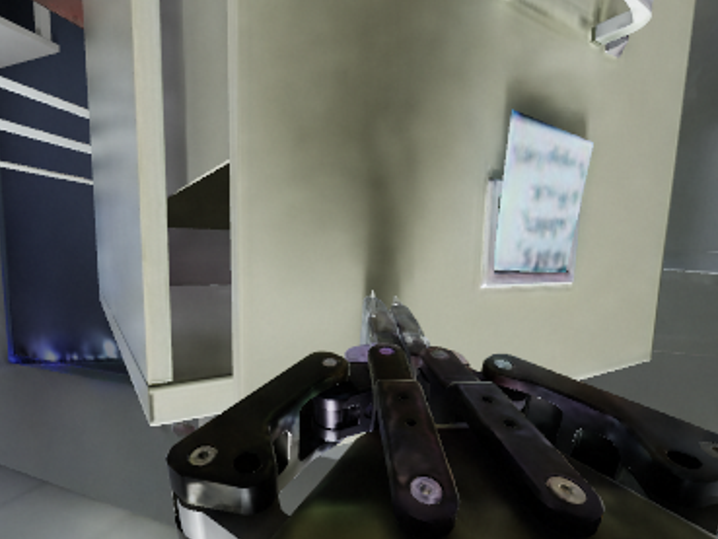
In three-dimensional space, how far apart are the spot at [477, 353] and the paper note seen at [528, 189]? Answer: 89 mm
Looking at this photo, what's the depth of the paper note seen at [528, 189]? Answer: 227 mm
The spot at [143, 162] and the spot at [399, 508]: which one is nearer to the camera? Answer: the spot at [399, 508]
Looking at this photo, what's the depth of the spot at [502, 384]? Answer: 120 mm
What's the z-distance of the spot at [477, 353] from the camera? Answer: 218 mm
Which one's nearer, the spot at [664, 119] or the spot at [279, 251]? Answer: the spot at [279, 251]
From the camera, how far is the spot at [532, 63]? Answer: 231 mm
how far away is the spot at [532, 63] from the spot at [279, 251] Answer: 175 mm
